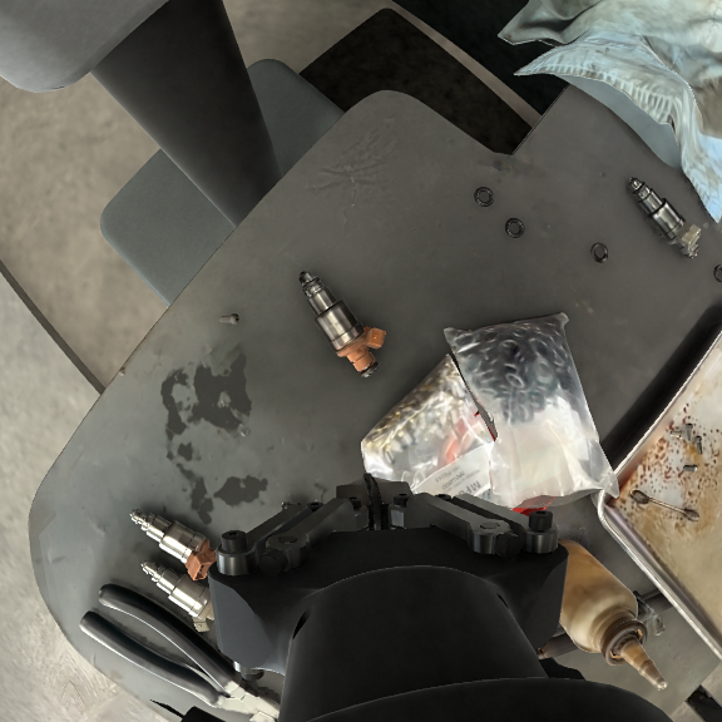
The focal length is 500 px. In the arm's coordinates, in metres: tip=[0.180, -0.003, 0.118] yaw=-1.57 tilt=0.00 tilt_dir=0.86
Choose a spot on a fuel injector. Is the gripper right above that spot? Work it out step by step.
Fuel injector: pixel (184, 550)
Going straight down, the gripper lands at: (359, 441)
Error right in the picture ≈ -0.120 m
Error up in the picture ≈ -0.068 m
Picture right, in the arm's axes = (cos(yaw), sin(yaw)) = (cos(-1.57), sin(-1.57)) = (0.001, -1.000)
Picture up, in the arm's axes = (-sin(yaw), cos(yaw)) = (1.000, 0.001)
Move = error right * picture right + error up * picture up = -0.120 * (0.001, -1.000) + (-0.068) * (1.000, 0.001) = (-0.068, 0.120) m
New position = tip + move = (0.180, -0.003) + (-0.068, 0.120) = (0.112, 0.117) m
Length of the move = sqrt((-0.068)^2 + 0.120^2) = 0.138 m
Lined up (within 0.02 m)? 0.138 >= 0.02, so no
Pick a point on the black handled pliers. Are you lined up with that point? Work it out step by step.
Black handled pliers: pixel (122, 642)
Going straight down, the gripper lands at: (359, 441)
Error right in the picture ≈ -0.188 m
Error up in the picture ≈ -0.155 m
Picture right, in the arm's axes = (cos(yaw), sin(yaw)) = (cos(-1.57), sin(-1.57)) = (0.001, -1.000)
Picture up, in the arm's axes = (-sin(yaw), cos(yaw)) = (1.000, 0.001)
Move = error right * picture right + error up * picture up = -0.188 * (0.001, -1.000) + (-0.155) * (1.000, 0.001) = (-0.155, 0.188) m
New position = tip + move = (0.180, -0.003) + (-0.155, 0.188) = (0.025, 0.185) m
Length of the move = sqrt((-0.155)^2 + 0.188^2) = 0.244 m
Lined up (within 0.02 m)? 0.244 >= 0.02, so no
